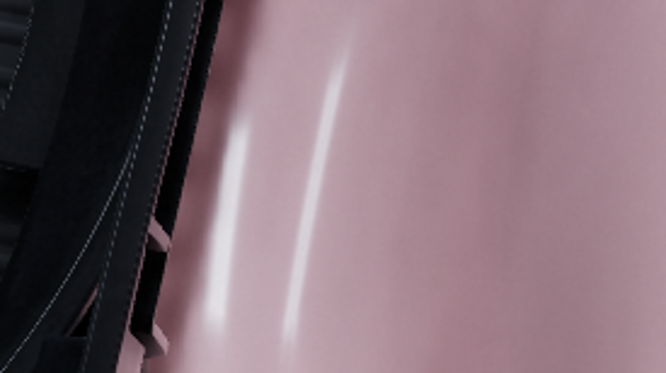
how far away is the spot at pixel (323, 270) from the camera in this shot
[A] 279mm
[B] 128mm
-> A
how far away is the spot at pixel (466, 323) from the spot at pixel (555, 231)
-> 19mm
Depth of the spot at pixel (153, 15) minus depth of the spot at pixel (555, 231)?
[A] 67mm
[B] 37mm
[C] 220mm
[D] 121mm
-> B
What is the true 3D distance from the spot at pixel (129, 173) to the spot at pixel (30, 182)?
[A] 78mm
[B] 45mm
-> A
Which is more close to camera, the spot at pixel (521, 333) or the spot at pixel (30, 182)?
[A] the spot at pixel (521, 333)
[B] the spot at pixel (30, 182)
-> A
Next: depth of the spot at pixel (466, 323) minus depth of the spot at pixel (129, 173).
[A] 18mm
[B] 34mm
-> B
